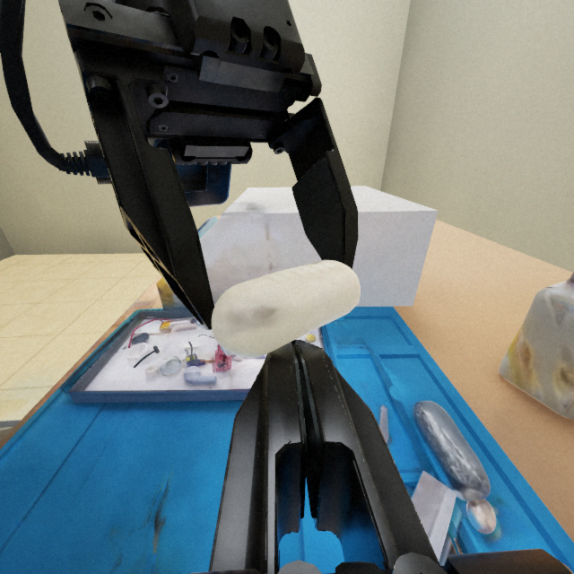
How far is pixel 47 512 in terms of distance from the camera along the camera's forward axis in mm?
125

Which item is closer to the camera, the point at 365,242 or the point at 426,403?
the point at 426,403

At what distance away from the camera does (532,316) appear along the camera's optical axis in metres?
0.177

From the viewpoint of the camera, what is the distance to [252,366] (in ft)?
0.681

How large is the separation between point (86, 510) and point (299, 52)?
21.7 centimetres

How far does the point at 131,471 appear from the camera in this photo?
0.141 meters

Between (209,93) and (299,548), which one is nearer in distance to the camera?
(209,93)

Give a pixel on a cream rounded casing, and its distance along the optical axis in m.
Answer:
(294, 297), 0.075 m

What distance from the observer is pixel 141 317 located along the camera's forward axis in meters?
0.263

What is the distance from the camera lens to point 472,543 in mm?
112

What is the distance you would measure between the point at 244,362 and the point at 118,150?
0.572ft

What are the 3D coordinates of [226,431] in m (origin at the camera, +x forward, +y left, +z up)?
(0.161, 0.039, -0.093)

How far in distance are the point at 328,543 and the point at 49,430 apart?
0.589ft

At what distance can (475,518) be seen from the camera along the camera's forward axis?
0.382ft

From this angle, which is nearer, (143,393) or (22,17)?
(22,17)

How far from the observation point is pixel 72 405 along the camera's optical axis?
0.177 metres

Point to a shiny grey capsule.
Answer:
(469, 475)

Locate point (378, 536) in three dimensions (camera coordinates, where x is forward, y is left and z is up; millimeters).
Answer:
(35, -13, -34)

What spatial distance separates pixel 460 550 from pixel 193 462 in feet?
0.446
